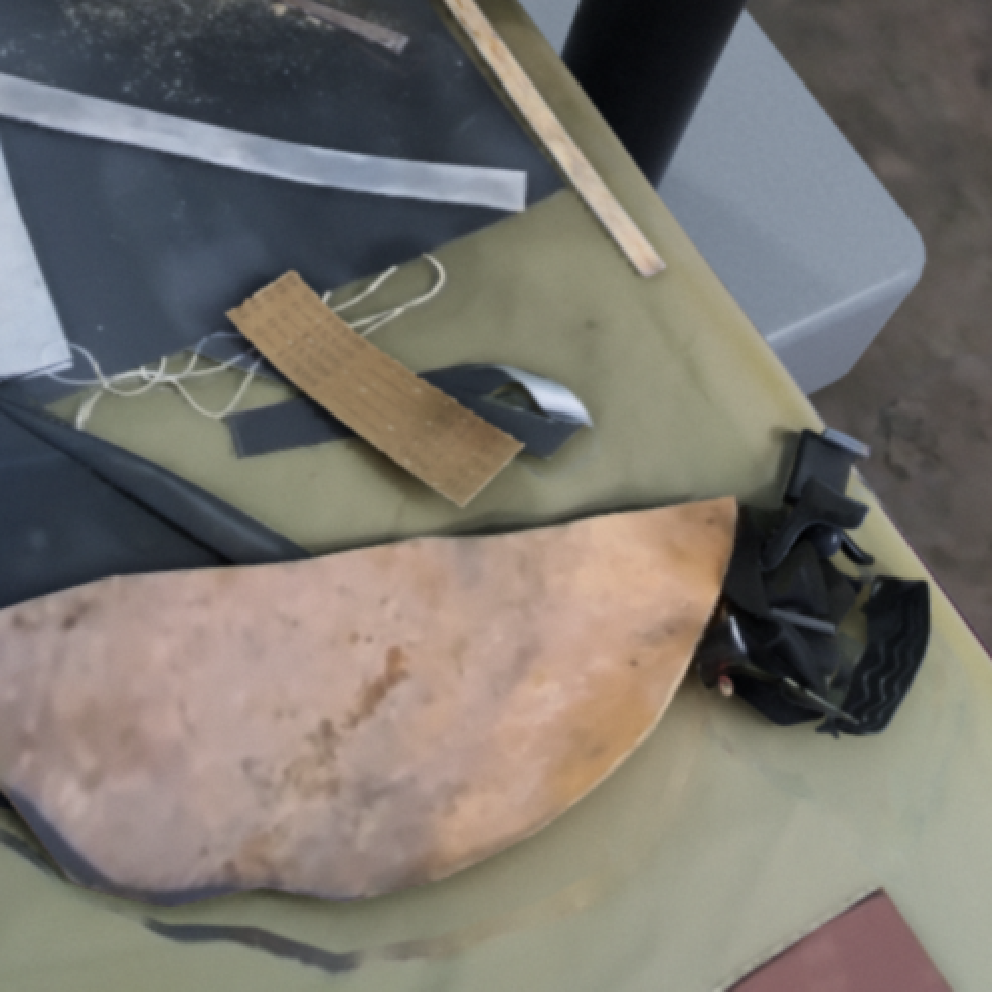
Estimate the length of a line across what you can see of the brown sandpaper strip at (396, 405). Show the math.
True size ≈ 19.8 cm
Edge pixels: (251, 296), (492, 477)
Apparent size = √((492 - 251)² + (477 - 296)²) = 301 px
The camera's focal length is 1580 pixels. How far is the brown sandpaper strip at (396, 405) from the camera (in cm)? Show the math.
Distance from the camera = focal length × true size / apparent size = 1580 × 19.8 / 301 = 103.9 cm
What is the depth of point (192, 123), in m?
1.096
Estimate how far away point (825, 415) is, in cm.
175.4
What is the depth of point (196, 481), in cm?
95.8
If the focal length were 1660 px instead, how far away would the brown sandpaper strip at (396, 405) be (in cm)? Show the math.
Distance from the camera = focal length × true size / apparent size = 1660 × 19.8 / 301 = 109.2 cm
